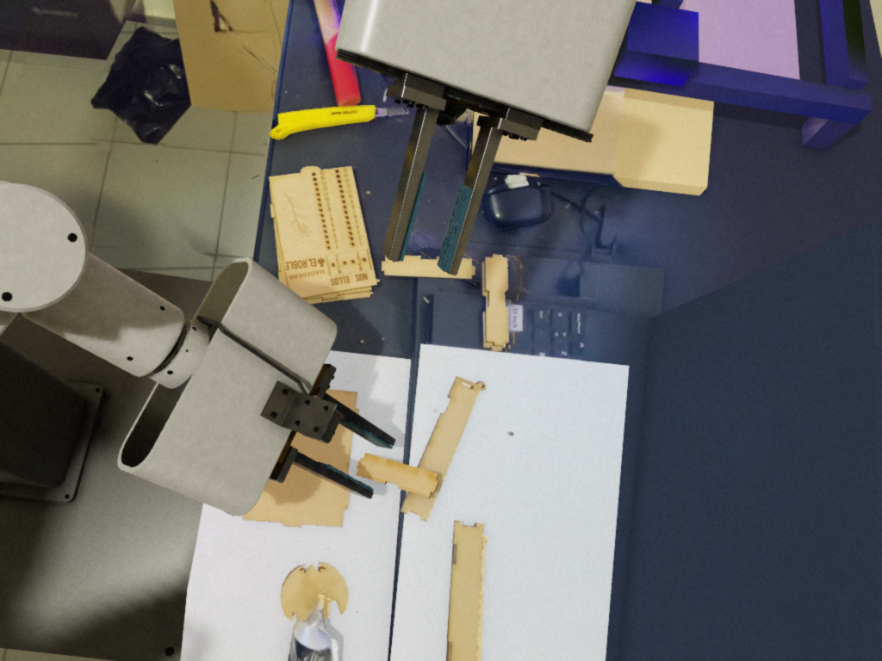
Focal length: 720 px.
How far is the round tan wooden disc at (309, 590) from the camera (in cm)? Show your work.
Actual size ≈ 5.4 cm
Edge pixels: (280, 594), (347, 587)
Size in the image = √((347 − 280)² + (594 − 587)²) = 67 px
Depth = focal length × actual size ÷ size in the image = 720 × 5.4 ÷ 67 = 58.0 cm
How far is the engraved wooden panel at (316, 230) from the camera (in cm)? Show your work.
Actual size ≈ 8.3 cm
Edge pixels: (279, 237), (364, 222)
Size in the image = √((364 − 279)² + (237 − 222)²) = 86 px
Depth = focal length × actual size ÷ size in the image = 720 × 8.3 ÷ 86 = 69.5 cm
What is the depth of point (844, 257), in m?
0.499
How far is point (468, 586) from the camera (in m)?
0.580
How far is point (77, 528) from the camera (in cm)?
103.4
